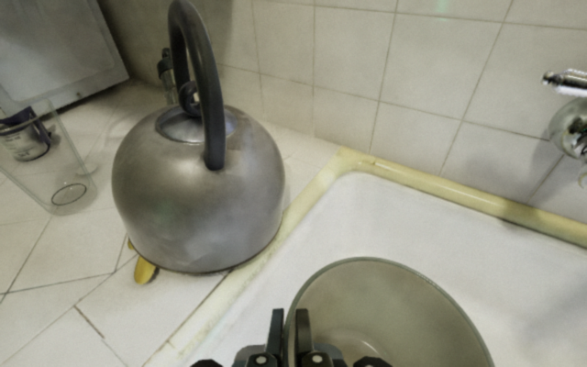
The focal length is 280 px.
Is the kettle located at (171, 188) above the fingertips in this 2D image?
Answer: yes
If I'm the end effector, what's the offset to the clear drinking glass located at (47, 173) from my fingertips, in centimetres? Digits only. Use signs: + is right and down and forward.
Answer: [-29.1, -7.7, 18.5]
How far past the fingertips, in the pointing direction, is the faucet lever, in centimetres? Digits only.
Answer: 7.1
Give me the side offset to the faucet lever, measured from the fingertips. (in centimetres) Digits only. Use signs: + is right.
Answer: 21.5
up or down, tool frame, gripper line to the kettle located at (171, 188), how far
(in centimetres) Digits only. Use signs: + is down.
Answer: -6.7
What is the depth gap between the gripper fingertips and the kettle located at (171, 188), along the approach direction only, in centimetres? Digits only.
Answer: 9.1
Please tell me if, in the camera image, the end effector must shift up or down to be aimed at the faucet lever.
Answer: up
